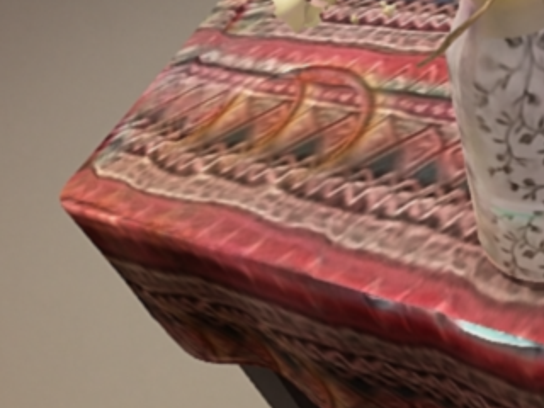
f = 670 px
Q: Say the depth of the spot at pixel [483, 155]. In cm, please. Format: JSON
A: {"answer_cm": 30.9}
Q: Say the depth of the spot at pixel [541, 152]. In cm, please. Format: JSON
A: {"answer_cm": 29.1}
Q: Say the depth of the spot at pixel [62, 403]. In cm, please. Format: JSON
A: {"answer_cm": 140.2}
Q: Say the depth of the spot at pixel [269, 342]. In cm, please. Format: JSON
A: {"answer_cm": 54.9}
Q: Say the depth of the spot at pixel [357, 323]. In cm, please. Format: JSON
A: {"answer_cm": 43.5}
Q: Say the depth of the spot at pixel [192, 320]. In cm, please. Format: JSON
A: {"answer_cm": 59.7}
